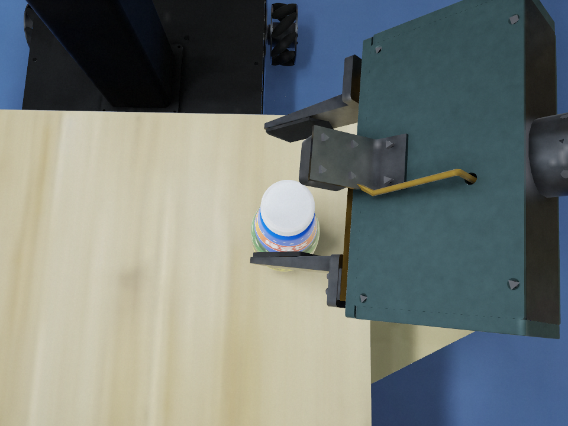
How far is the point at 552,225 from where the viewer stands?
8.57 inches

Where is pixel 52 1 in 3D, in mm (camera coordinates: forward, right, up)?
(709, -338, 310)

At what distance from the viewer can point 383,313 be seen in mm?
227

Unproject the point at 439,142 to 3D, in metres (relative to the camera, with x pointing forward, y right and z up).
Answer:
(0.225, 0.070, 0.032)

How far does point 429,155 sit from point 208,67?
97.9cm

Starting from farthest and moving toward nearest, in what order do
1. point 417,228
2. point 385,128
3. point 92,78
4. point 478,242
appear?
point 92,78
point 385,128
point 417,228
point 478,242

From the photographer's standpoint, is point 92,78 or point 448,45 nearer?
point 448,45

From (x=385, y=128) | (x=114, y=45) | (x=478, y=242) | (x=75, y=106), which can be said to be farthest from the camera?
(x=75, y=106)

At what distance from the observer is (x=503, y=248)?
0.196 metres

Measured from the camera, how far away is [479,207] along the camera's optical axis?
206mm

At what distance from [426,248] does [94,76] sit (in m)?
0.889

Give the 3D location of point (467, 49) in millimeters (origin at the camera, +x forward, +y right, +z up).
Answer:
(225, 83, 74)

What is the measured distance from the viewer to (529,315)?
19.0 centimetres

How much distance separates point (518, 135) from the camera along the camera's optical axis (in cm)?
20.1

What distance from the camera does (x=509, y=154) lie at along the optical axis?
202 millimetres

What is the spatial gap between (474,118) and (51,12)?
728 millimetres

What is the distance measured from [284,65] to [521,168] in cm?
122.9

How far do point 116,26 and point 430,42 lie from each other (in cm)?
66.4

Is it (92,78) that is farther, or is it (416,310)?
(92,78)

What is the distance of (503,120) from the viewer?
207mm

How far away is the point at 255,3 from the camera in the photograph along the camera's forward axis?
3.797 ft

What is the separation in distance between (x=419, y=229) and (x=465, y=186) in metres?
0.027

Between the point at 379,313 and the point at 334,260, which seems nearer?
the point at 379,313
